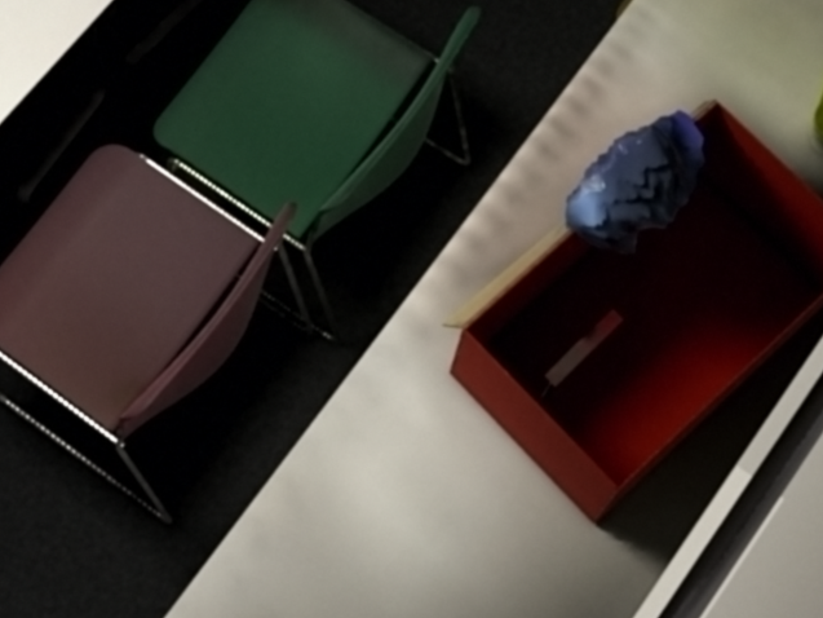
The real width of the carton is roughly 0.32 metres.
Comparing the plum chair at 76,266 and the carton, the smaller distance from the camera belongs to the carton.
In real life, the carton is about 0.53 metres long.
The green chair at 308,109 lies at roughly 3.80 metres from the camera.
